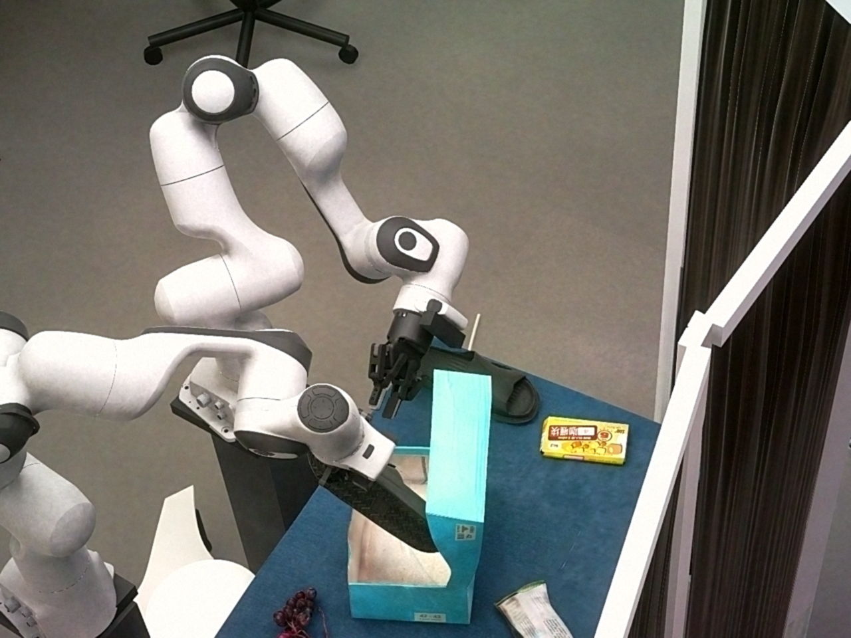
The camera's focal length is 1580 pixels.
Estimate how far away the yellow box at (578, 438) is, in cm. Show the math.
Physical span ~ 15.2 cm
Endpoints: (541, 435), (626, 444)
Span in the image = sqrt((626 - 541)**2 + (444 - 435)**2) = 85 px
Distance from the camera = focal length * physical span / span in the image = 1580 * 15.2 / 85 = 282.5 cm
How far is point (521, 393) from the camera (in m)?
2.903
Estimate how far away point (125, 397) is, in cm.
211.0
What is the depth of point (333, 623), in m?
2.632
